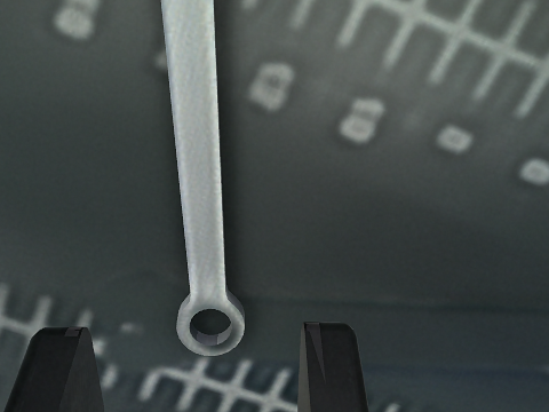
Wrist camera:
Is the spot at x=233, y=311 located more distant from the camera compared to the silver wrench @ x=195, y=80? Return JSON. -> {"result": true}
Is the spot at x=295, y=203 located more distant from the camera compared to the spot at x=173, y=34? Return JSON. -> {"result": true}
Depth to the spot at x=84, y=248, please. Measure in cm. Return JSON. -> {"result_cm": 15.7}
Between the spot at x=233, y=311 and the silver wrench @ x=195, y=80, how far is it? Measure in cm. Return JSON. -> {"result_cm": 5.4}
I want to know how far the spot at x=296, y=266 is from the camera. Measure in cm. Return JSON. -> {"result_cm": 16.0}
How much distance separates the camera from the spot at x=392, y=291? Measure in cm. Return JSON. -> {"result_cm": 16.4}
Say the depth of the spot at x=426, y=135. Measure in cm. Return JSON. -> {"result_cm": 14.7}
